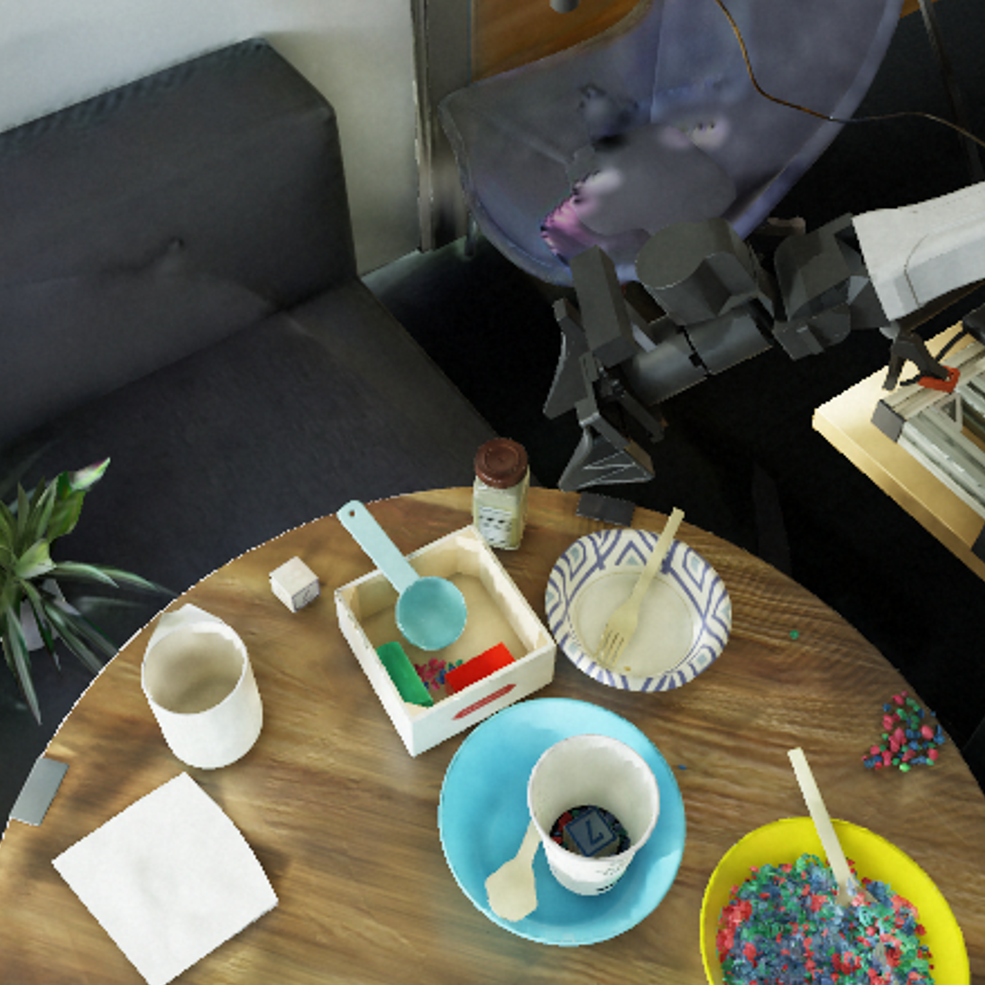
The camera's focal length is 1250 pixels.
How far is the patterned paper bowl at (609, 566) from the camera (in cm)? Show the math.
Real size ≈ 15.3 cm
Edge pixels: (545, 610), (731, 610)
Size in pixels = 731 - 545 = 186 px
Depth = focal length · real size / size in pixels = 1250 · 15.3 / 186 = 102.8 cm
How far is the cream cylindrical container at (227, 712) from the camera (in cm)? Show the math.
Real size ≈ 12.5 cm
Edge pixels: (174, 613), (228, 763)
Size in pixels = √((228 - 174)² + (763 - 613)²) = 159 px
Depth = focal length · real size / size in pixels = 1250 · 12.5 / 159 = 98.3 cm
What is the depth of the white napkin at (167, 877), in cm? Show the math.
Real size ≈ 12.9 cm
Edge pixels: (121, 813), (217, 946)
Size in pixels = √((217 - 121)² + (946 - 813)²) = 164 px
Depth = focal length · real size / size in pixels = 1250 · 12.9 / 164 = 98.3 cm
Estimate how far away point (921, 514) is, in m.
1.318
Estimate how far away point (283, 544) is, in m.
1.123
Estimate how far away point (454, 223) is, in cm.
279.0
